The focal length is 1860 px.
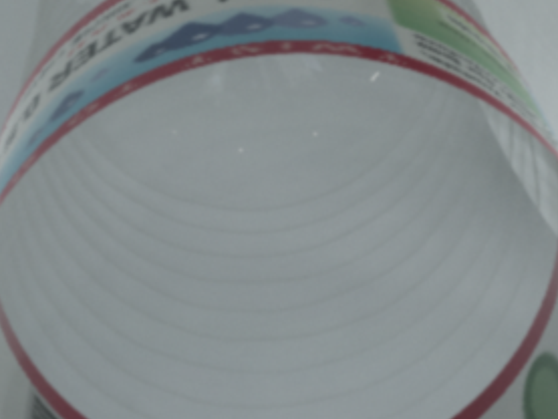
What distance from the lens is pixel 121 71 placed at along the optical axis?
0.170 metres

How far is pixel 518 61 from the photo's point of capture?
263mm

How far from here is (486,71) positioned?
0.178 meters

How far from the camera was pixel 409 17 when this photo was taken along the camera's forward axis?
0.181 metres

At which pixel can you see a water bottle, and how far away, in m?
(220,252), 0.142 m
